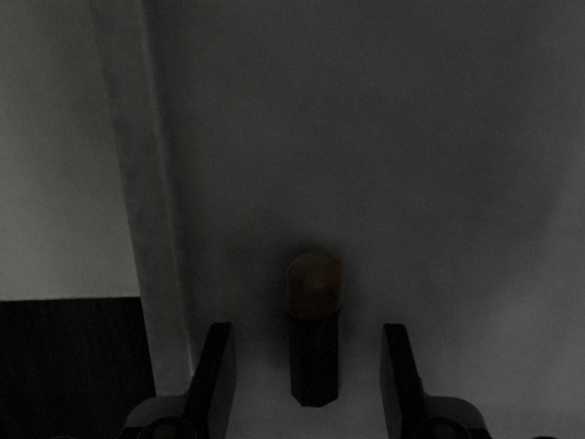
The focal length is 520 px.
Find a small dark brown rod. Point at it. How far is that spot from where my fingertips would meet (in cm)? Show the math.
Where the fingertips would meet: pixel (308, 347), depth ~ 15.3 cm
Small dark brown rod: pixel (317, 366), depth ~ 14.6 cm
Forward = object depth - fingertip depth = 14.6 - 15.3 = -0.7 cm
Right of the fingertips ~ 0.3 cm
Down from the fingertips ~ 0.4 cm
Distance = sqrt(forward**2 + right**2 + down**2) = sqrt((-0.7)**2 + 0.3**2 + 0.4**2) = 0.9 cm
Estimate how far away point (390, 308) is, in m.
0.160
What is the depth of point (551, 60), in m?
0.128
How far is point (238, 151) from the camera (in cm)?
13.8
